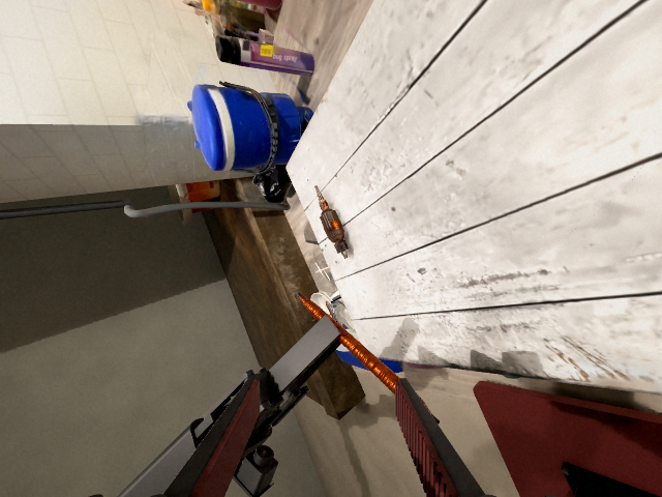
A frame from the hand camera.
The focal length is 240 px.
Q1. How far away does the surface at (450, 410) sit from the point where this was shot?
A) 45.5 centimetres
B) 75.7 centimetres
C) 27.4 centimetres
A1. B)

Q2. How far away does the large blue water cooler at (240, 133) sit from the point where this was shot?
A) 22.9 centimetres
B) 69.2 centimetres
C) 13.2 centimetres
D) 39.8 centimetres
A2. B)

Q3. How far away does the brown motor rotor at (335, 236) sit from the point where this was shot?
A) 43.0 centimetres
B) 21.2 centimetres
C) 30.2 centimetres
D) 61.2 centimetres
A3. A)

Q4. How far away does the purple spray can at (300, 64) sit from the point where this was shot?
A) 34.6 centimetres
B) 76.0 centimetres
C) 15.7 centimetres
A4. B)

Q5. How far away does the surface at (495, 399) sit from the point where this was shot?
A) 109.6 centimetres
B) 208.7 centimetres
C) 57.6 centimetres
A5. C)

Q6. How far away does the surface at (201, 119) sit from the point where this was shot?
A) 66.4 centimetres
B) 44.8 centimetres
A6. A)

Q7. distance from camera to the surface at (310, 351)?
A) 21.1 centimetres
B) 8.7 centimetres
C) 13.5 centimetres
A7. A)

